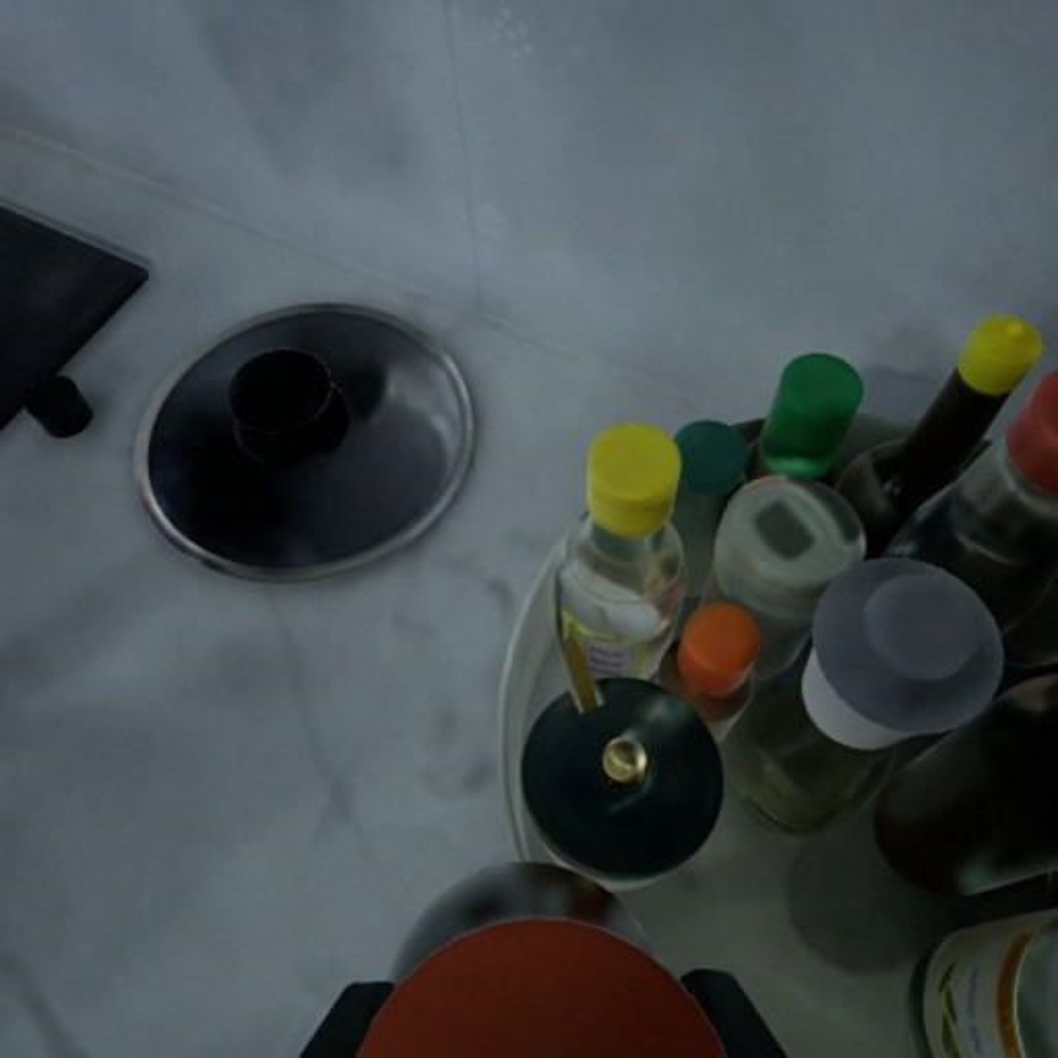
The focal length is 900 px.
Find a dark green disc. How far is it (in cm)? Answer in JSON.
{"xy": [610, 761], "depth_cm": 30.8}
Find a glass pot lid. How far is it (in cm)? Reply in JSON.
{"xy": [238, 437], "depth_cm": 49.4}
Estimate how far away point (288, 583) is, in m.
0.472
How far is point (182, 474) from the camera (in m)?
0.498
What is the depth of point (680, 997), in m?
0.070
